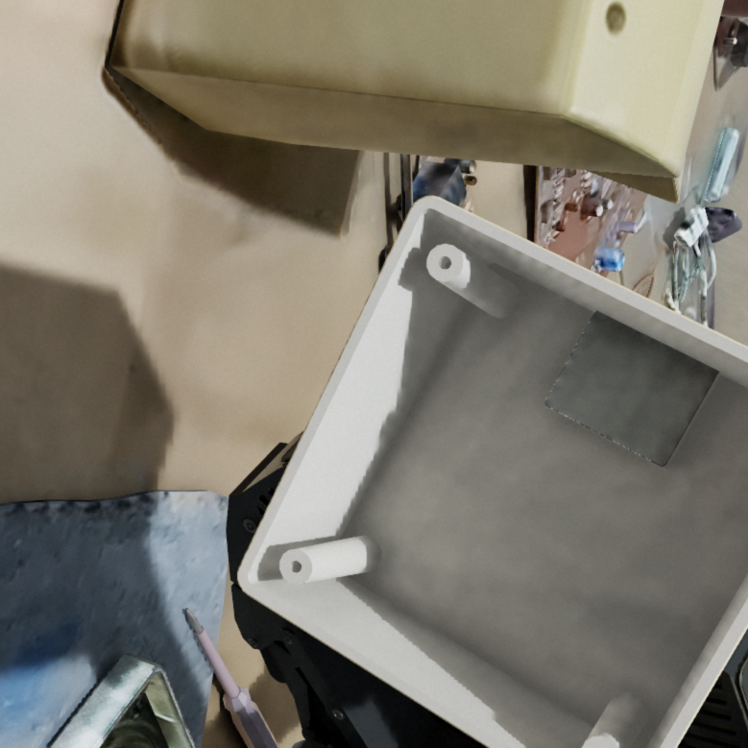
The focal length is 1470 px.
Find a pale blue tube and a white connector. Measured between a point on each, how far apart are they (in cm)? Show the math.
Pale blue tube: pixel (724, 158), depth ≈ 96.3 cm
White connector: pixel (695, 214), depth ≈ 91.6 cm
Gap in the image plane ≈ 5.4 cm
Depth gap = 96.3 − 91.6 = 4.7 cm
Total distance = √(gap in the image plane² + depth gap²) = √(5.4² + 4.7²) = 7.2 cm
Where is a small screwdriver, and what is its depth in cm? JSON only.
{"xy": [247, 727], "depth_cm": 59.8}
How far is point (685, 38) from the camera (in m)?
0.415
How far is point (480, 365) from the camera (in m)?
0.357
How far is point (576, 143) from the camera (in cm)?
40.9
